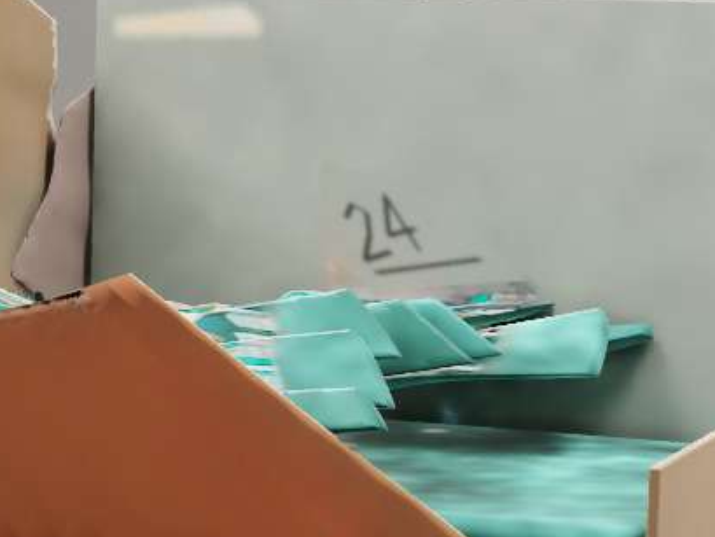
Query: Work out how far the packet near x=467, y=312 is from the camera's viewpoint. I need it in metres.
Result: 1.40 meters
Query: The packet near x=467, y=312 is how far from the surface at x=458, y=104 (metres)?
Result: 0.11 meters
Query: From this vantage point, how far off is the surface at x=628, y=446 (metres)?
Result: 1.36 meters
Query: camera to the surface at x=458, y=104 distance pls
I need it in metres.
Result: 1.42 meters
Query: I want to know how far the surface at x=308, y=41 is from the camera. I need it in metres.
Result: 1.44 meters
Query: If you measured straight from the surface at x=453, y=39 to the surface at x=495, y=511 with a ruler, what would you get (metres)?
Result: 0.34 meters
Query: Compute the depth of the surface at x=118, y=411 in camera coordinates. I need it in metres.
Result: 1.15 meters
